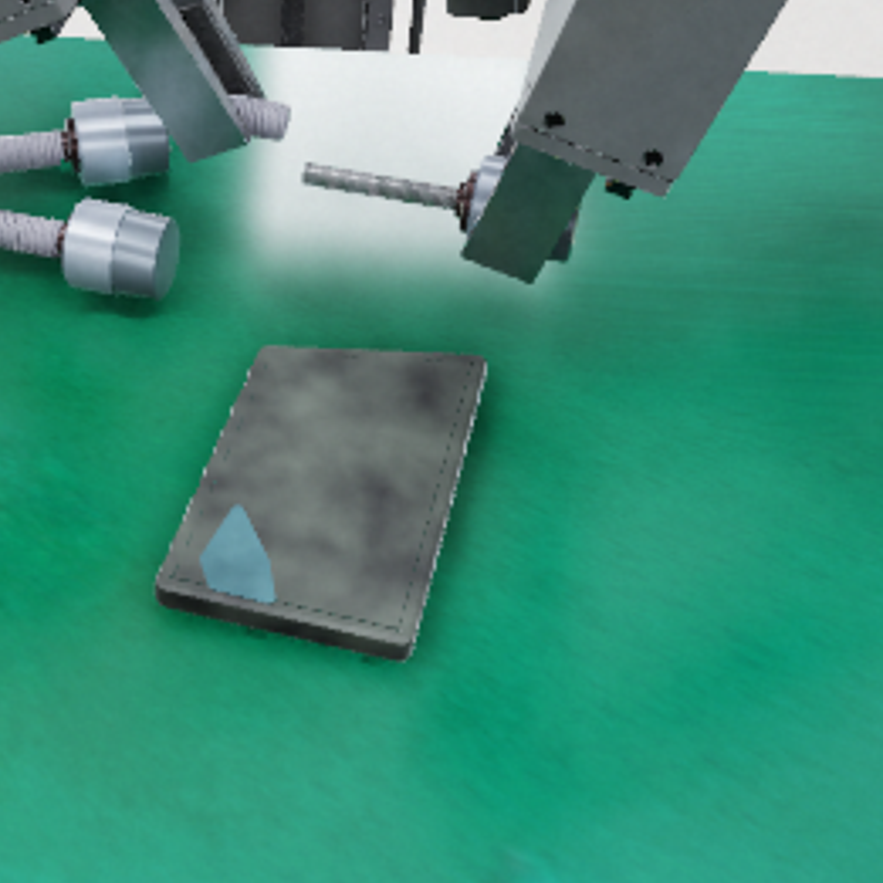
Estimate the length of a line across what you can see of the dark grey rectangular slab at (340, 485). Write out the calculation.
True size ≈ 7.6 cm
Endpoints: (213, 452), (446, 514)
Apparent size = √((446 - 213)² + (514 - 452)²) = 241 px
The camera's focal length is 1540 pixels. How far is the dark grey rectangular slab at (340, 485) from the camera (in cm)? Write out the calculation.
Distance = focal length · true size / apparent size = 1540 · 7.6 / 241 = 48.6 cm
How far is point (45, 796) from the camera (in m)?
0.42
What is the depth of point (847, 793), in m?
0.43
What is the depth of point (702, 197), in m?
0.60
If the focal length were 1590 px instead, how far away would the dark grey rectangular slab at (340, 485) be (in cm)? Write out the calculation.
Distance = focal length · true size / apparent size = 1590 · 7.6 / 241 = 50.1 cm
